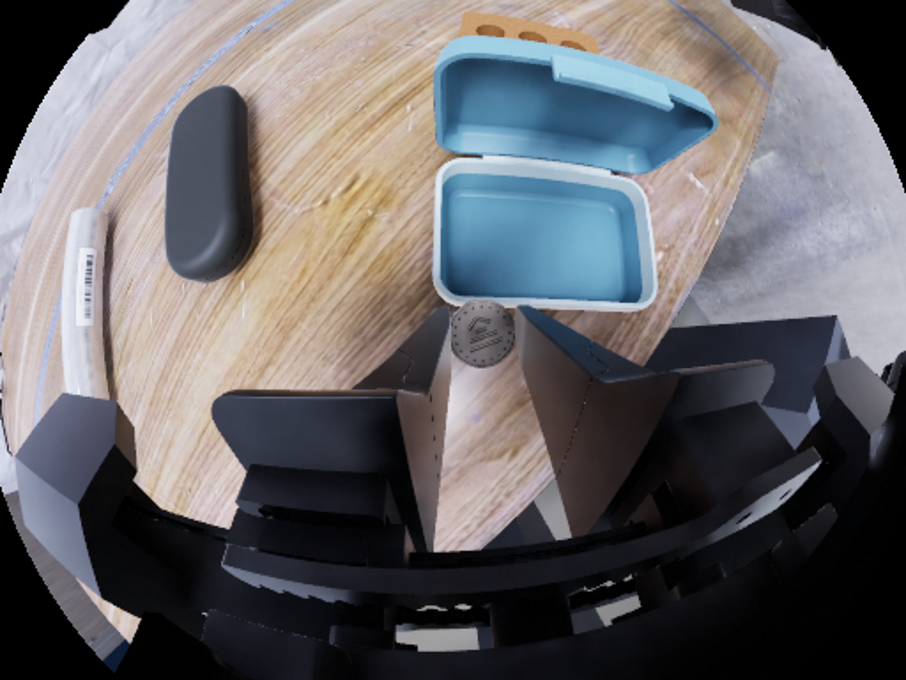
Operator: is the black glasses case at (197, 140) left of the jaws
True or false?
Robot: true
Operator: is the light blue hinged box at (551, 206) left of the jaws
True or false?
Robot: false
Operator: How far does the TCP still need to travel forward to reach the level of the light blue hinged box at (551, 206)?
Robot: 95 millimetres
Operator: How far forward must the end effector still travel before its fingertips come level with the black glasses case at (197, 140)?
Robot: 104 millimetres
